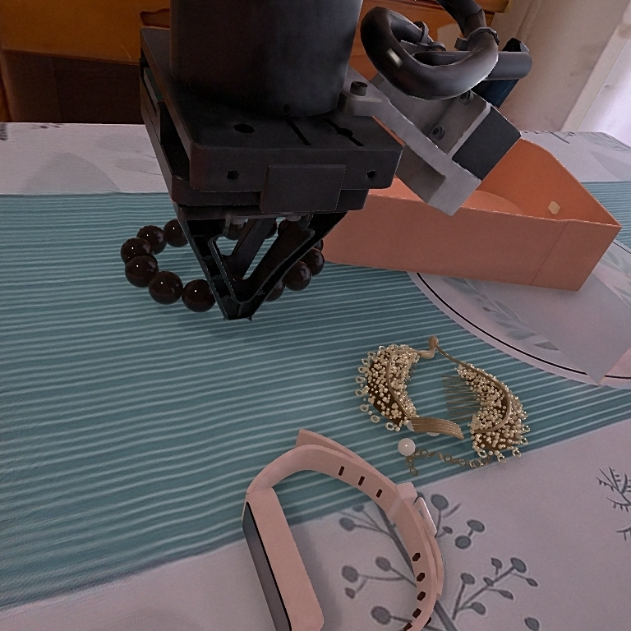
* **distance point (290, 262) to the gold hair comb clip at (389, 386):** 6.9 cm
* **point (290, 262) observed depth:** 20.6 cm
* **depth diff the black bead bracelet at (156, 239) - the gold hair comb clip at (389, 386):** 3.4 cm
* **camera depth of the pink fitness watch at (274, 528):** 15.3 cm
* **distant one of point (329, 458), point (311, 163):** Point (329, 458)
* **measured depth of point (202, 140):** 12.5 cm
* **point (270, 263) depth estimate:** 20.6 cm
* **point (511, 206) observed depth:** 41.2 cm
